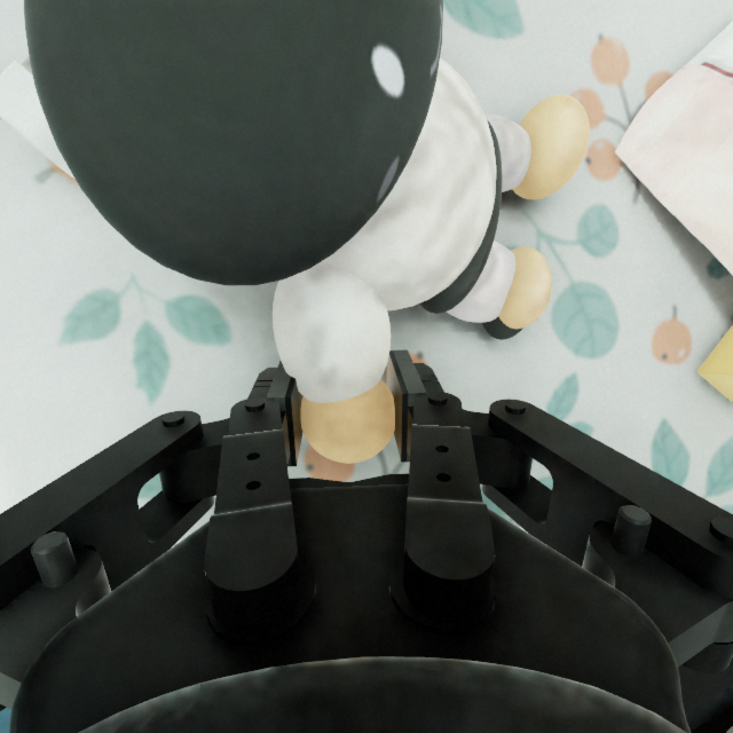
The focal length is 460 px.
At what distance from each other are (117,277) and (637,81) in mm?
231

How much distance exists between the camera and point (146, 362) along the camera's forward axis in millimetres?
172

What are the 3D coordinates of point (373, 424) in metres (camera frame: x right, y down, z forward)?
(0.002, 0.017, 0.135)

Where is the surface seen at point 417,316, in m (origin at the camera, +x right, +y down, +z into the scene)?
(0.021, -0.021, 0.188)

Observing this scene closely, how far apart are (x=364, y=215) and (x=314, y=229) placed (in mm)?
13

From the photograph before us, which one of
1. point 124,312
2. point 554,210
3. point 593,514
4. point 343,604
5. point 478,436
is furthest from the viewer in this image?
point 554,210

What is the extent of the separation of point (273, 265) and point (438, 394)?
0.055 m

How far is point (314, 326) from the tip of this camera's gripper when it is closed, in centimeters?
3.6

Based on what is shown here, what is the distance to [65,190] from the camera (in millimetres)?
164

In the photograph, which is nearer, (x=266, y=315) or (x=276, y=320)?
(x=276, y=320)

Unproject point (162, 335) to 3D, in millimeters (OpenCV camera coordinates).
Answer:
(-77, -12, 172)

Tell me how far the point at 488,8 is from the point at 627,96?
0.071 metres

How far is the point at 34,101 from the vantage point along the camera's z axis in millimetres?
126

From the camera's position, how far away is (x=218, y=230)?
0.075 meters

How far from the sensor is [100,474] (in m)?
0.090

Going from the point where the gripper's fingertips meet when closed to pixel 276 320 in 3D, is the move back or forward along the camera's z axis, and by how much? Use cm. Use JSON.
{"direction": "back", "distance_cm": 2.4}

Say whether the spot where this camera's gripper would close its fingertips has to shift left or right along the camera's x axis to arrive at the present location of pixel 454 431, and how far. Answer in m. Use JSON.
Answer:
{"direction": "right", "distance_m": 0.025}

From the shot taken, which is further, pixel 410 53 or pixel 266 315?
pixel 266 315

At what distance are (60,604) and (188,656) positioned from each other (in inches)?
1.17

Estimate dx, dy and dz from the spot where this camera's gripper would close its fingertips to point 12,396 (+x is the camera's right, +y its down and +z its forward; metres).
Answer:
(-0.121, 0.005, 0.010)

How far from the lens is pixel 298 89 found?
0.066m

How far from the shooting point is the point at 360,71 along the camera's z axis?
0.226ft

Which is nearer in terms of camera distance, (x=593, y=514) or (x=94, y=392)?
(x=593, y=514)

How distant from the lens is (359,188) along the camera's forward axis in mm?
80

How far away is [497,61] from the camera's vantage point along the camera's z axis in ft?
0.622

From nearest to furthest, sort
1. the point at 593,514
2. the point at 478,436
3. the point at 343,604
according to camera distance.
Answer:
1. the point at 343,604
2. the point at 593,514
3. the point at 478,436

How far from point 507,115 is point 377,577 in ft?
0.631
